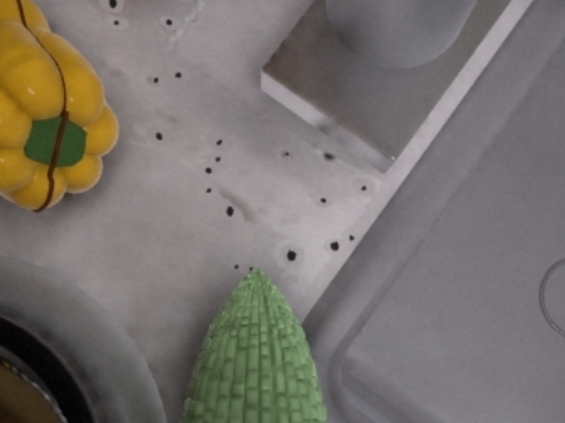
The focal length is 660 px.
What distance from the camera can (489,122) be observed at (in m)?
0.208

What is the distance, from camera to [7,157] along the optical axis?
0.540 feet

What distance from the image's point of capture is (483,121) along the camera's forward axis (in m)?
0.208

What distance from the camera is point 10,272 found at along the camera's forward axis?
192mm

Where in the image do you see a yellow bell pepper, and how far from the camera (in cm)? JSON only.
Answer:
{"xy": [31, 132], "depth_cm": 16.6}

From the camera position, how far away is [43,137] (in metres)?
0.169

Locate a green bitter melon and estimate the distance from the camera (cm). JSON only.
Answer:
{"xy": [247, 355], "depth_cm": 16.3}

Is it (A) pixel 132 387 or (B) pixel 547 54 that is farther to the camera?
(B) pixel 547 54

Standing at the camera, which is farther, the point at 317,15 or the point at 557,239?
the point at 557,239

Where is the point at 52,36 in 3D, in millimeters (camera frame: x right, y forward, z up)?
(-65, 181, 49)

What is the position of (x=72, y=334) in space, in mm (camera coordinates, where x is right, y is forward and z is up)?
(-61, 187, -36)

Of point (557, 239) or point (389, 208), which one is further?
point (557, 239)

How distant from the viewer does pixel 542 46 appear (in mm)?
212

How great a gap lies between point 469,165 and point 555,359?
0.348 feet

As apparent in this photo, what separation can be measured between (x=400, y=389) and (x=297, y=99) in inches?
5.11

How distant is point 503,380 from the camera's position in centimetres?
26.3

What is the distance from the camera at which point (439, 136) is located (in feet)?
0.681

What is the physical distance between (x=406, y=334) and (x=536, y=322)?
0.052 meters

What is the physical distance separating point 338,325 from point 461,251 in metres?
0.095
